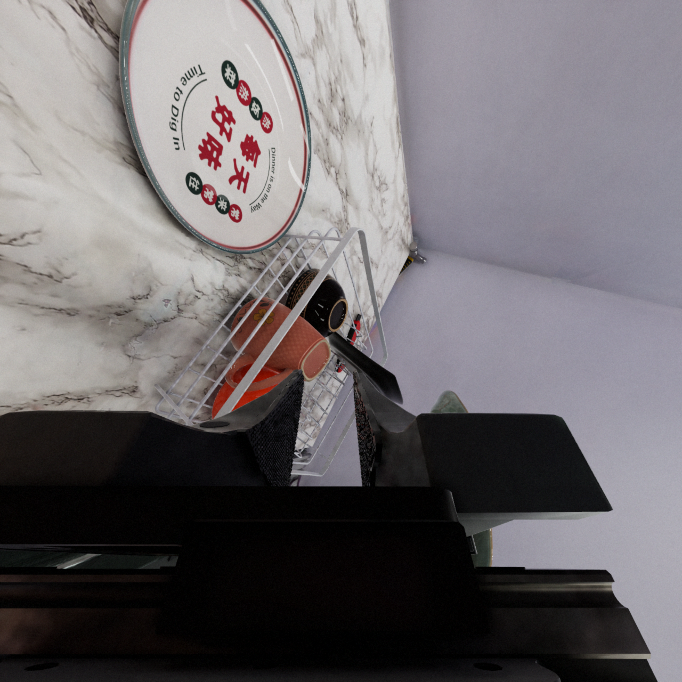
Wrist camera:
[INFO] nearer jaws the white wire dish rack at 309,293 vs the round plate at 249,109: The white wire dish rack.
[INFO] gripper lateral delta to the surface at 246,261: Left 11 centimetres.
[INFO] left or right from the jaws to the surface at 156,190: Left.
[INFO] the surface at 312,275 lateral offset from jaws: Left 3 centimetres.
